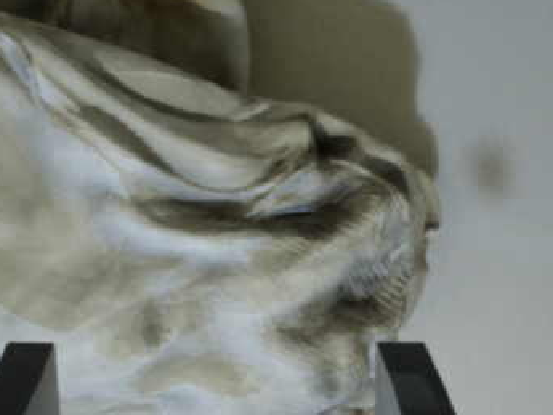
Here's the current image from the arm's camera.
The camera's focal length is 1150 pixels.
- Compare the depth of the spot at pixel x=339, y=258 and the spot at pixel x=542, y=109; which is closer to the camera?
= spot at pixel x=339, y=258
- How distant is the spot at pixel x=542, y=109 from the spot at pixel x=339, y=258, in m? Number only.
= 0.112
- How much distance separates the camera from the spot at pixel x=180, y=132, in m? Number only.
= 0.273
- Is the spot at pixel x=308, y=64 farther from the camera than the spot at pixel x=146, y=191, or is it the other way around?
= spot at pixel x=308, y=64
- How far away does the spot at pixel x=148, y=101 sit from the point where this was shot, in m? Number only.
= 0.277
